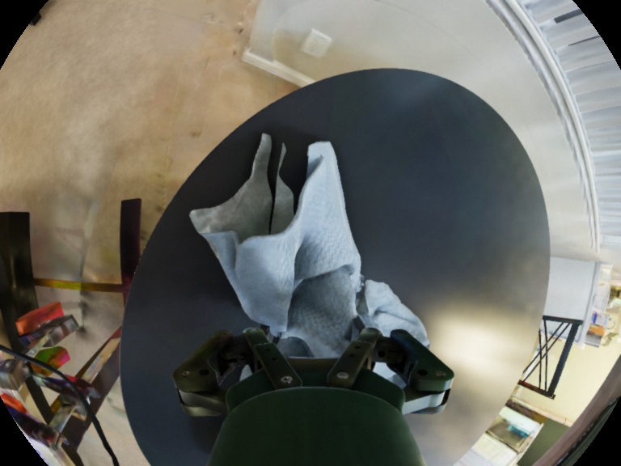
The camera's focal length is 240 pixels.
[request] How far off is the light blue cloth at (301, 271) from whoever took this picture? Write numbers in words.
[reply] seventeen centimetres
[request] Note to self: check how much farther pixel (524, 229) is from the camera than pixel (179, 444). Write numbers in words.
[reply] twenty-one centimetres
[request] Where along the depth axis is pixel (363, 273), counting from the camera? Write numbers in words.
[reply] twenty-four centimetres
[request] Distance of pixel (249, 226) from the lens? Write numbers in words.
[reply] sixteen centimetres
[request] Do you think pixel (324, 172) or pixel (503, 164) is closer to the camera?
[reply] pixel (324, 172)
[request] Where along the depth axis is pixel (432, 342), counting from the camera? Write numbers in words.
[reply] twenty-nine centimetres
[request] Between pixel (249, 226) and the light blue cloth at (301, 271), how far is it? Write numbers in words.
[reply] five centimetres
